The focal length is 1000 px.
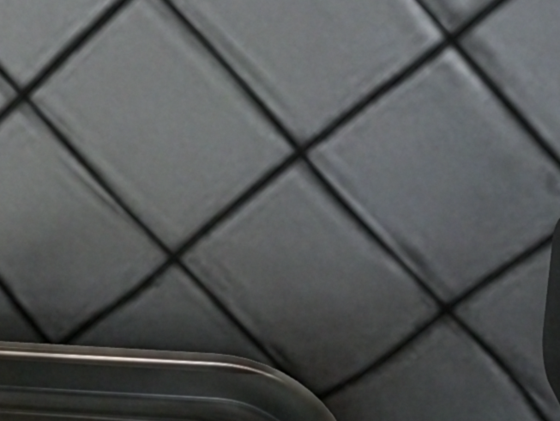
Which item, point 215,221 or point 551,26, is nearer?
point 551,26

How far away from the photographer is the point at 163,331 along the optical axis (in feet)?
0.76

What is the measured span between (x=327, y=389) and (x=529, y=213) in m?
0.06

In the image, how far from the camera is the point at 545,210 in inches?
8.38

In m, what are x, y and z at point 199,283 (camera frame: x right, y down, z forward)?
(-0.018, 0.017, 0.226)

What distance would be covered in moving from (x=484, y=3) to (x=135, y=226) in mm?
89

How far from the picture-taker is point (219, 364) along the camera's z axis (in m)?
0.21

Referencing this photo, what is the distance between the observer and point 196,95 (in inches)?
8.27

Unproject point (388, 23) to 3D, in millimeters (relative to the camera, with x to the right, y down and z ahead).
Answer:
(22, -38, 201)

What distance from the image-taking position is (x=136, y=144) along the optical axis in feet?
0.71

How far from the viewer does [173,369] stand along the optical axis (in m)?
0.21

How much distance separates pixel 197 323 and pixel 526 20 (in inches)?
3.87

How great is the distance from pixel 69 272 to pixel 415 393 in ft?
0.28

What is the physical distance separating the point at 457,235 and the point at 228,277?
51 millimetres

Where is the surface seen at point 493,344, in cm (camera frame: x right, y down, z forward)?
(4.8, 3.0, 22.4)

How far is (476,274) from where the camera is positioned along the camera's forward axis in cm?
21.9

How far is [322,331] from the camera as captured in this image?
0.23m

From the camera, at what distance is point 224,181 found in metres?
0.22

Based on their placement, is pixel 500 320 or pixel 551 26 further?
pixel 500 320
